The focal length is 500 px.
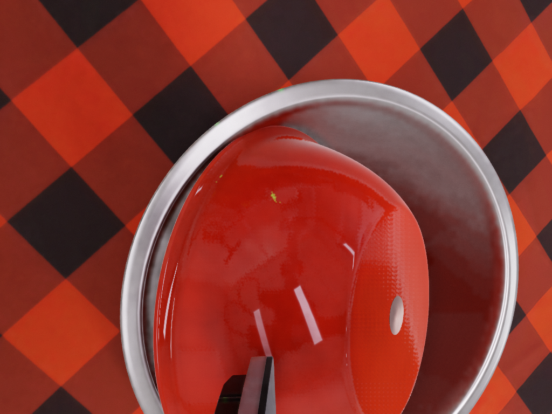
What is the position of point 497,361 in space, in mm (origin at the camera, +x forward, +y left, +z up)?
(261, -116, -81)

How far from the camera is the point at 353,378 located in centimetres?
17.3

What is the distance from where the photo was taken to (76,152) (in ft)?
0.828

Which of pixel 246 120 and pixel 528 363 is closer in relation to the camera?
pixel 246 120

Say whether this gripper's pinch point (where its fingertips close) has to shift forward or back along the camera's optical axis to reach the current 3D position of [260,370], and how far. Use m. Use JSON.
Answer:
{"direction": "back", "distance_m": 0.026}

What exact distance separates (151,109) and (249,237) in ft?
0.400

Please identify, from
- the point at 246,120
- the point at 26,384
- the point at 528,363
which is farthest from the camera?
the point at 528,363

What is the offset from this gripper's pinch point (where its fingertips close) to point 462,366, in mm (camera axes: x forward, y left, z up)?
(106, -56, -36)

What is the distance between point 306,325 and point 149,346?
0.075 meters

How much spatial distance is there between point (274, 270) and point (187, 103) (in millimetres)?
134

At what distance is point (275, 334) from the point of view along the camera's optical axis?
0.539 ft

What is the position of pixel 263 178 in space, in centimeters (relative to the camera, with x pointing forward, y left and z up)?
(18.8, 0.5, 1.1)

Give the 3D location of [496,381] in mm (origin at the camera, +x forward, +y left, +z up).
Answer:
(360, -160, -127)

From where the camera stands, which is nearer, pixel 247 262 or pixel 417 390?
pixel 247 262

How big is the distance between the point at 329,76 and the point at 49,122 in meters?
0.154

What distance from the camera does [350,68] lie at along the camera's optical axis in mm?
295

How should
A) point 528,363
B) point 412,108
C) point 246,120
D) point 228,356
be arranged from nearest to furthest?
point 228,356, point 246,120, point 412,108, point 528,363

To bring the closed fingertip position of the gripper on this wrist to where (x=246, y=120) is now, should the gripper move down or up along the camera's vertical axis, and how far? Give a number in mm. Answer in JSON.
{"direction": "up", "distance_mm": 84}

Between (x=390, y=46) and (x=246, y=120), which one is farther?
(x=390, y=46)

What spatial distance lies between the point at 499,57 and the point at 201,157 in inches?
9.15

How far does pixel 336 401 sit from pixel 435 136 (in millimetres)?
132

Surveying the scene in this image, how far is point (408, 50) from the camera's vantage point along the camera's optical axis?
305 mm

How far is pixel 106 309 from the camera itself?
0.873 feet

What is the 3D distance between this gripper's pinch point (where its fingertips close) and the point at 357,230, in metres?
0.047

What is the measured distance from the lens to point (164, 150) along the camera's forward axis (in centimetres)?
26.6

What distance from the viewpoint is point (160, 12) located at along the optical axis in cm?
25.7

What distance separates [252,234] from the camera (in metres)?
0.173
